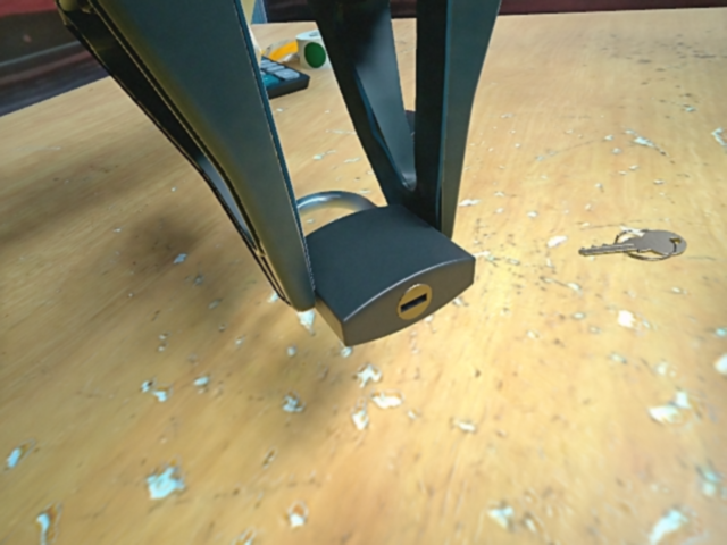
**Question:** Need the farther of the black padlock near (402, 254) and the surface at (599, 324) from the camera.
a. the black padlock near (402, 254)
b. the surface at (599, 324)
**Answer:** b

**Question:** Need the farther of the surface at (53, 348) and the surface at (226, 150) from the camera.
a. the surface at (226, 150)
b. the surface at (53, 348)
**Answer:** b

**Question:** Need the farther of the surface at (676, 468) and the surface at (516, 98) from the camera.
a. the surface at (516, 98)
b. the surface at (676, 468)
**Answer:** a

